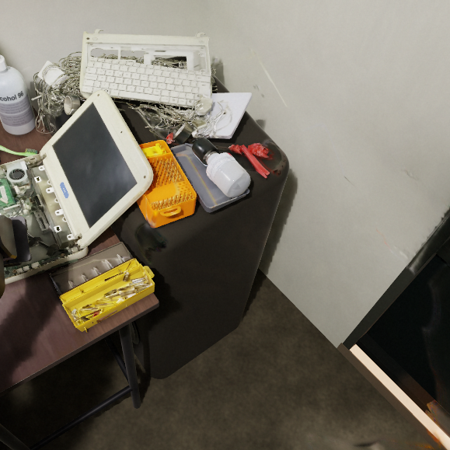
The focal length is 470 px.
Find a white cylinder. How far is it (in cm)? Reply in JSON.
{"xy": [232, 172], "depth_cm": 84.3}
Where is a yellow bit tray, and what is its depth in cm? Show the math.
Pixel: (92, 287)
Opposite edges: (69, 316), (149, 268)
Span in the image = √((149 − 69)² + (316 − 268)²) = 93 px
Physical span ≈ 16.2 cm
Distance = focal length × physical span / span in the image = 470 × 16.2 / 93 = 81.9 cm
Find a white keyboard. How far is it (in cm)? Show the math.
Pixel: (115, 84)
Opposite edges: (85, 75), (210, 91)
Span in the image = √((210 − 85)² + (91 − 75)²) = 126 px
Physical span ≈ 25.2 cm
Distance = focal length × physical span / span in the image = 470 × 25.2 / 126 = 94.0 cm
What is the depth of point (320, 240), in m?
1.37
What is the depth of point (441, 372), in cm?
130.5
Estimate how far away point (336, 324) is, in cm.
153.1
